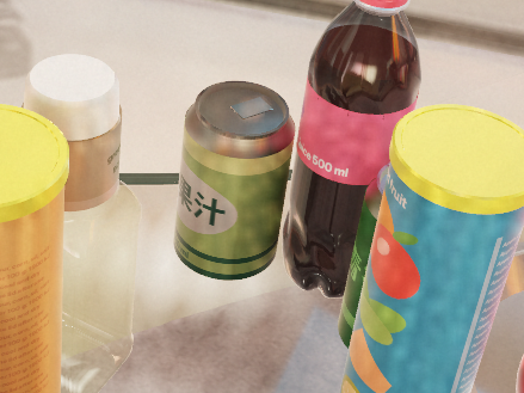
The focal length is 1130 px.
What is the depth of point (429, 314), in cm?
53.1
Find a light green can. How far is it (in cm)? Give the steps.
Pixel: (236, 163)
Opposite edges: (215, 279), (247, 81)
Span in pixels = sqrt((247 - 215)**2 + (279 - 81)**2) = 201 px
True span ~ 12.4 cm
Distance from the camera = focal length * true span / span in pixels = 1130 * 12.4 / 201 = 69.7 cm
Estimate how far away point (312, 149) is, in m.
0.646
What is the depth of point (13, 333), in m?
0.491
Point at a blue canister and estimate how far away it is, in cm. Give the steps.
Pixel: (449, 295)
Opposite edges: (365, 273), (499, 301)
Span in pixels = sqrt((499 - 365)**2 + (301 - 273)**2) = 137 px
True span ~ 6.6 cm
Distance from the camera = focal length * true span / span in pixels = 1130 * 6.6 / 137 = 54.4 cm
